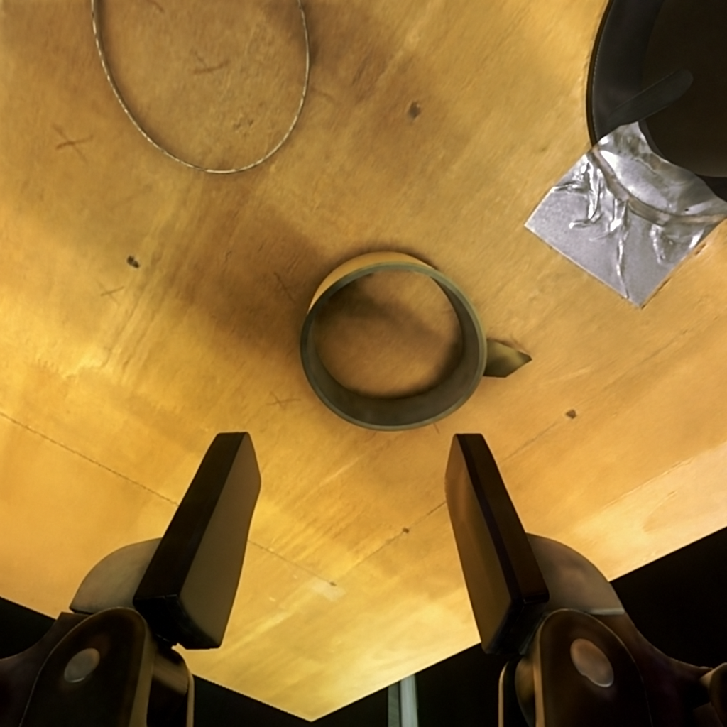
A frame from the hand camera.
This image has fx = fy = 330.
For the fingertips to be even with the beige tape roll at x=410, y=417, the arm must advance 6.2 cm.
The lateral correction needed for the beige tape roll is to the right.
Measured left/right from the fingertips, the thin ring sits 9.4 cm to the left.
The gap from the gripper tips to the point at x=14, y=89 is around 19.4 cm.
